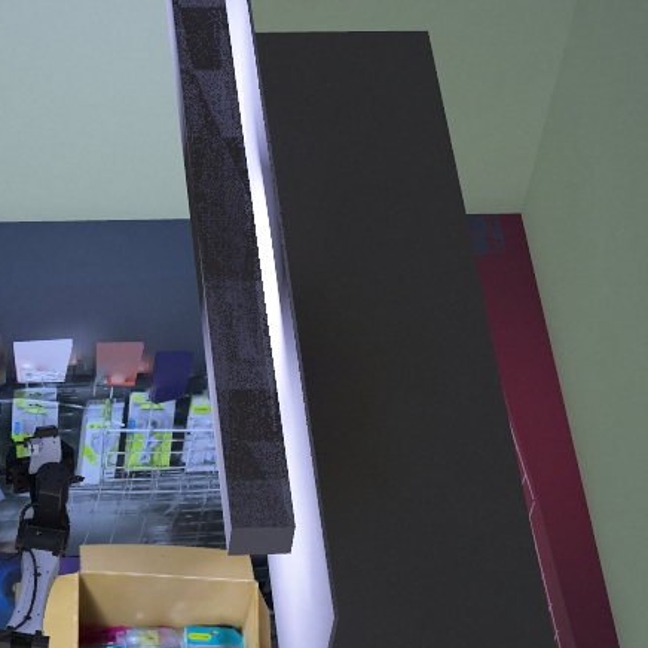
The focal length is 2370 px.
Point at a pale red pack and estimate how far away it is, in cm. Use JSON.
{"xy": [115, 364], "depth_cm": 402.6}
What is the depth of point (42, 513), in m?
4.030
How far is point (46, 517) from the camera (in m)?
4.036
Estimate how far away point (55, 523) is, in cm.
404.4
